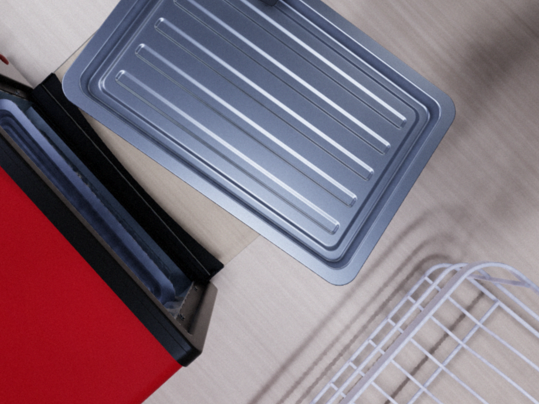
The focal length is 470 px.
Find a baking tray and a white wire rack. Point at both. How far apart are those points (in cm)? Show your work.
Baking tray: at (247, 90), depth: about 31.3 cm
White wire rack: at (528, 284), depth: about 34.9 cm
Offset in the image plane: about 25.0 cm
Depth offset = 34.9 - 31.3 = 3.6 cm
Straight-line distance = sqrt(offset in the image plane^2 + depth offset^2) = sqrt(25.0^2 + 3.6^2) = 25.3 cm
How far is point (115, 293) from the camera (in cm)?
27.7
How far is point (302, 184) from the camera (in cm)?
31.2
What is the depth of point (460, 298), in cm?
45.0
